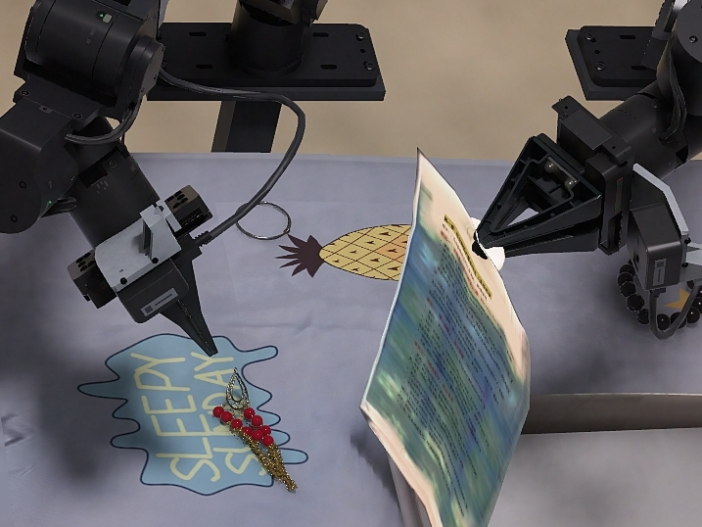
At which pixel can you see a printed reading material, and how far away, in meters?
[471,412], 1.673 meters

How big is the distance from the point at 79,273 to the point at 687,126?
41.5cm

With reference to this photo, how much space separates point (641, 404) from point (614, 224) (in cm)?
31.2

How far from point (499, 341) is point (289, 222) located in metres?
0.424

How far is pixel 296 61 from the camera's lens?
83.95 inches

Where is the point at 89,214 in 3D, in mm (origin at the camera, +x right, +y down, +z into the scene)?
(-174, -33, 1644)

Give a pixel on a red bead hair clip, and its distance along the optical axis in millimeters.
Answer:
[278, 465], 1833 millimeters

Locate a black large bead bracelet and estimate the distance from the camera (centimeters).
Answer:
[629,288], 202.0 centimeters

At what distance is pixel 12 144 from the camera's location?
1555 millimetres

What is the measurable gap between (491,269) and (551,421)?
343mm

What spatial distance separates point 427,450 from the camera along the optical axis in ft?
5.780

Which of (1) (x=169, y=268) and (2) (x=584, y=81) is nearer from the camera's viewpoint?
(1) (x=169, y=268)

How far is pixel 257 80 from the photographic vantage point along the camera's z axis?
83.60 inches

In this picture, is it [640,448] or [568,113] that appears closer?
[568,113]

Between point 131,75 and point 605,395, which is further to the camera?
point 605,395

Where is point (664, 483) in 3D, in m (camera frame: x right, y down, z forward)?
(0.241, 0.169, 1.902)

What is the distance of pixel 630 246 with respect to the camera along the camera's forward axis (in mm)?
1593

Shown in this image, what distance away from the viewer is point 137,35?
5.232 feet

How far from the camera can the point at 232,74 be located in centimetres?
211.9

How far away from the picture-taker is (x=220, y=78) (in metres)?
2.113
